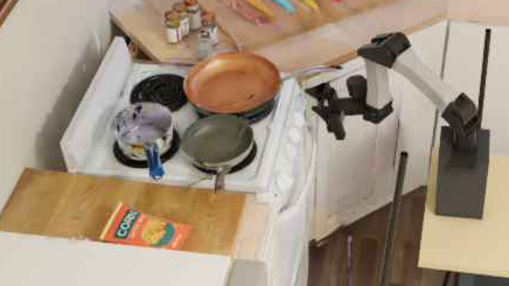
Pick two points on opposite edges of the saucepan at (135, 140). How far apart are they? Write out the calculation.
Real size ≈ 15.3 cm
Edge pixels: (116, 139), (171, 142)
Size in pixels = √((171 − 116)² + (142 − 139)²) = 55 px
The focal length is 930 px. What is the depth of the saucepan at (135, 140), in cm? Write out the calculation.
Depth = focal length × real size / size in pixels = 930 × 15.3 / 55 = 258.7 cm
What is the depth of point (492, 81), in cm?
347.4
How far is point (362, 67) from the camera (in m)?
3.142
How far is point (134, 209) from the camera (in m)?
2.449
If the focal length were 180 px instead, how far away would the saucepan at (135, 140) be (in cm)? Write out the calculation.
Depth = focal length × real size / size in pixels = 180 × 15.3 / 55 = 50.1 cm
